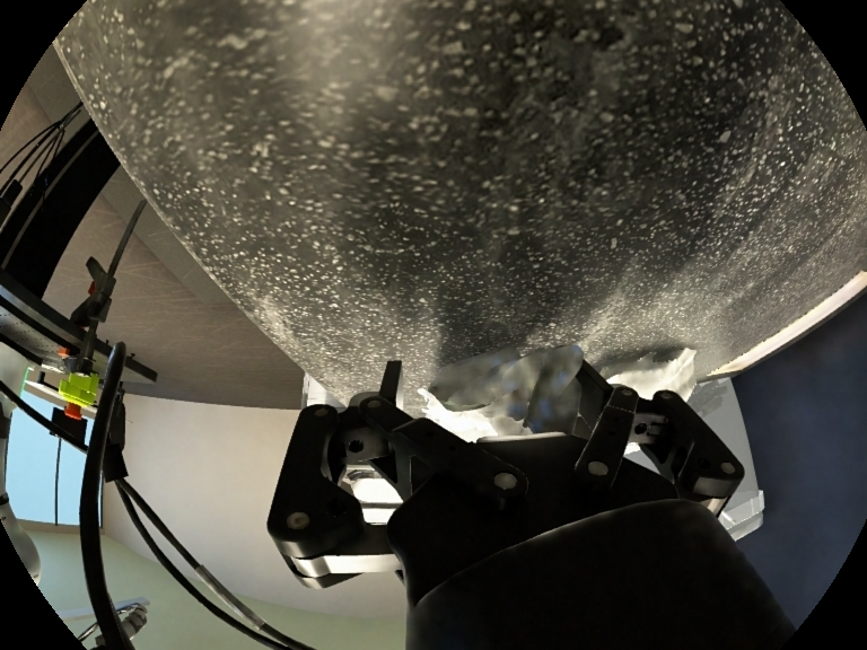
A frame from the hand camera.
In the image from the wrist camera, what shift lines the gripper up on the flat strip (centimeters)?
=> right 40.0, up 0.3
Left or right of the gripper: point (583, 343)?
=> right
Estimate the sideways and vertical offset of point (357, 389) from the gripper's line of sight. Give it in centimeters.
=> left 9.5, down 7.6
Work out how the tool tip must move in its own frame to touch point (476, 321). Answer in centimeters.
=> left 0.3, up 2.2, forward 0.9
